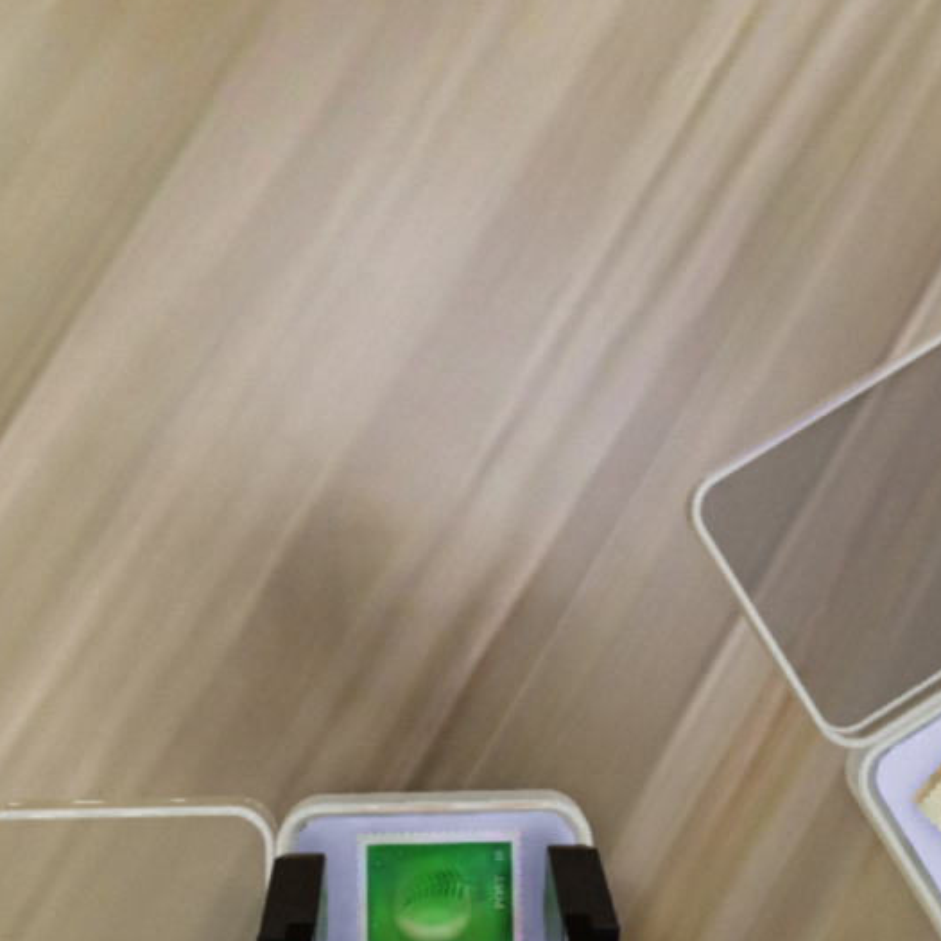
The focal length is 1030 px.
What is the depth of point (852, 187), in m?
0.205
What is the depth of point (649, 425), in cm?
20.1
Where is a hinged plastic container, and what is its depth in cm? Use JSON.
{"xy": [868, 572], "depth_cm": 19.8}
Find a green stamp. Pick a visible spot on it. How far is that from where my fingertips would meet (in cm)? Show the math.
Where the fingertips would meet: pixel (436, 888), depth ≈ 17.0 cm
Green stamp: pixel (429, 904), depth ≈ 18.6 cm
Forward = object depth - fingertip depth = 18.6 - 17.0 = 1.6 cm
Right of the fingertips ≈ -0.1 cm
Down from the fingertips ≈ 1.0 cm
Total distance = √(forward² + right² + down²) = √(1.6² + (-0.1)² + 1.0²) = 1.9 cm
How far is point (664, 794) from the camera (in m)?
0.197
